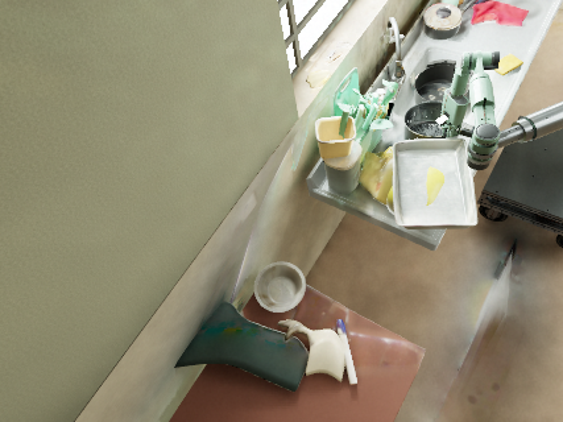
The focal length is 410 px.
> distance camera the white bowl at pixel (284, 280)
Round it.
165 cm
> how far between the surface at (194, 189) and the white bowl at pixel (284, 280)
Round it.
66 cm
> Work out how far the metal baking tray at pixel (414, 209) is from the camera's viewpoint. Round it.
149 cm
